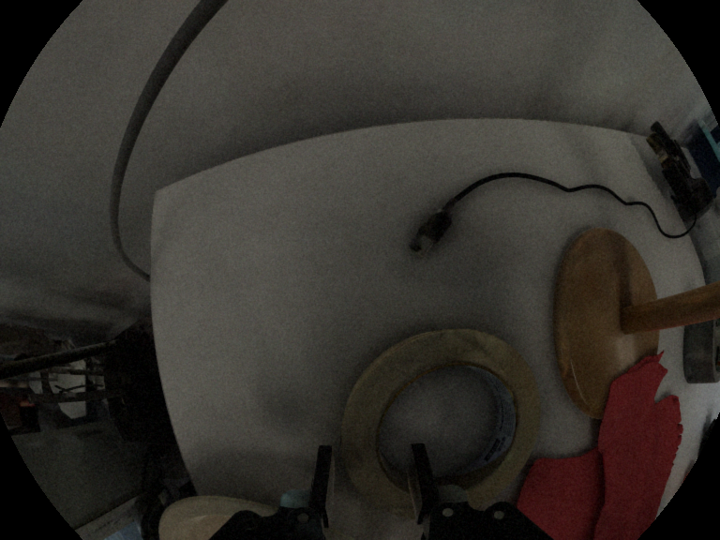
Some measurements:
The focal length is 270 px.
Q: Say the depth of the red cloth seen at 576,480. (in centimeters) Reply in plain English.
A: Maybe 11.2 cm.
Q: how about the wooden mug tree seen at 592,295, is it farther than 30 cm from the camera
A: No
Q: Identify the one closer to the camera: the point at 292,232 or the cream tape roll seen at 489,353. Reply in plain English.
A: The cream tape roll seen at 489,353 is nearer the lens.
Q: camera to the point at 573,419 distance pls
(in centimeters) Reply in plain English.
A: It's about 13.3 cm away.
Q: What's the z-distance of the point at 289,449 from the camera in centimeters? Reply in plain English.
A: 13.2 cm or so.
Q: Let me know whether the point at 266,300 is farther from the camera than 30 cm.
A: No
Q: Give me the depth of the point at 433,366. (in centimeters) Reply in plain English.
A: 12.4 cm, roughly.
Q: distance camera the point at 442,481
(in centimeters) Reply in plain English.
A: Its depth is about 12.1 cm.
